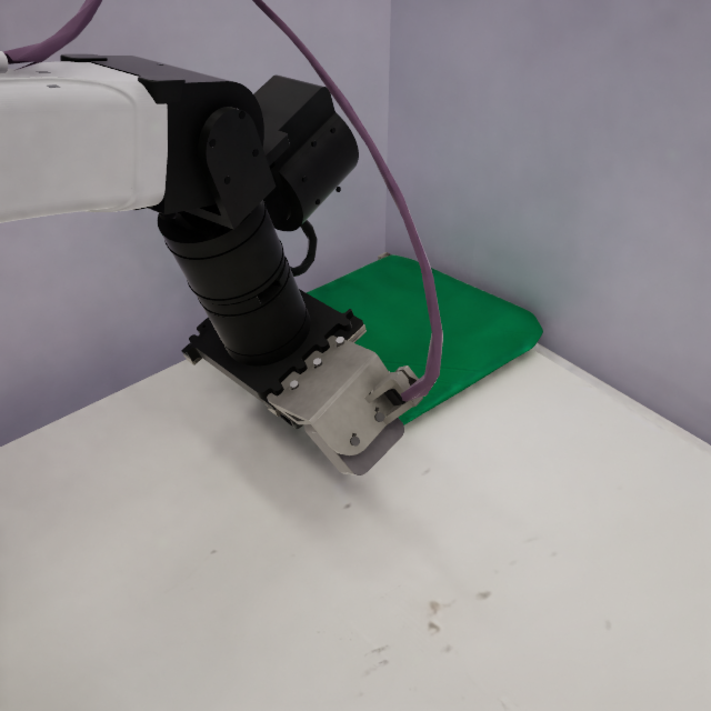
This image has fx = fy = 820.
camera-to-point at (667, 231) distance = 56.0 centimetres
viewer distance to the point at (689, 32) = 49.2 centimetres
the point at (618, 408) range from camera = 60.8 centimetres
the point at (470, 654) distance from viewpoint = 45.2 centimetres
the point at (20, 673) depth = 44.7 centimetres
